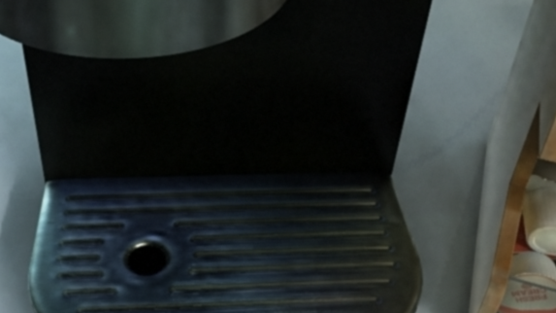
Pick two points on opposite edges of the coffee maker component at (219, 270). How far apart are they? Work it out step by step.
Physical span ≈ 19.5 cm
Edges: (28, 275), (420, 266)
Apparent span = √((420 - 28)² + (275 - 266)²) = 392 px
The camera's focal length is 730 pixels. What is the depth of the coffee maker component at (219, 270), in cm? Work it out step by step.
Distance from the camera = focal length · physical span / apparent span = 730 · 19.5 / 392 = 36.3 cm
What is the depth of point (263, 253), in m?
0.37
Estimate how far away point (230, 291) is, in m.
0.35
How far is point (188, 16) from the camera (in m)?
0.22
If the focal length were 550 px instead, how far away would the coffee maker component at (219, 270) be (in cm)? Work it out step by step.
Distance from the camera = focal length · physical span / apparent span = 550 · 19.5 / 392 = 27.4 cm
